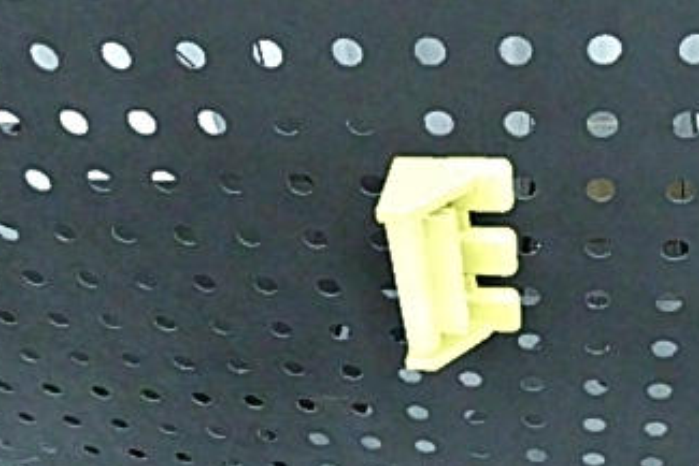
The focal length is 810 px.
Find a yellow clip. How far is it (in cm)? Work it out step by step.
Pixel: (435, 288)
Edges: (398, 287), (461, 275)
Apparent size = √((461 − 398)² + (287 − 275)²) = 64 px
Physical size ≈ 1.4 cm
Distance = focal length × physical size ÷ apparent size = 810 × 1.4 ÷ 64 = 17.7 cm
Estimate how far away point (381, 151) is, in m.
0.17
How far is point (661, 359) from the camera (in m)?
0.20
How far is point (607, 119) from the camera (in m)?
0.73
